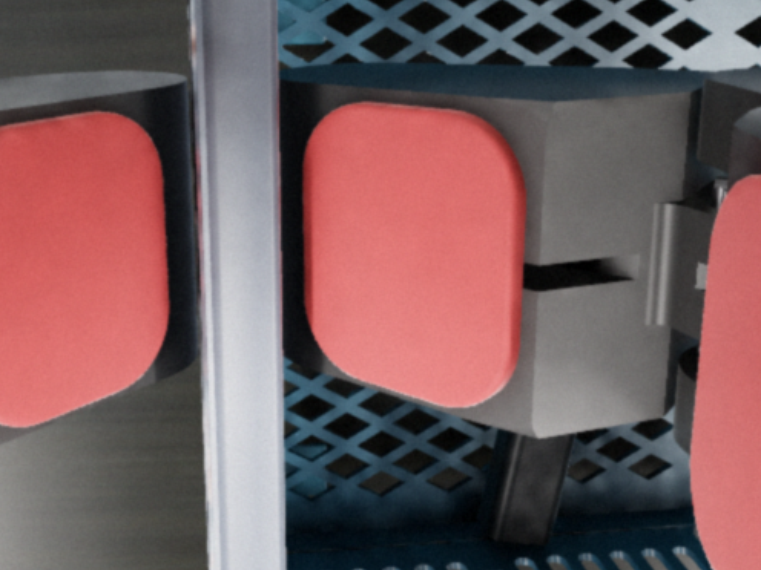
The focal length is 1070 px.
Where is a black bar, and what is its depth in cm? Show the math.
Pixel: (527, 491)
Opposite edges: (486, 475), (561, 492)
Size in pixels = sqrt((561 - 486)^2 + (492 - 475)^2) = 77 px
Physical size: about 2.1 cm
Distance from the camera = focal length * physical size / size in pixels = 1070 * 2.1 / 77 = 29.2 cm
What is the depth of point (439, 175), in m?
0.117
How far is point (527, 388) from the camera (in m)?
0.118
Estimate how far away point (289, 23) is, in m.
0.273
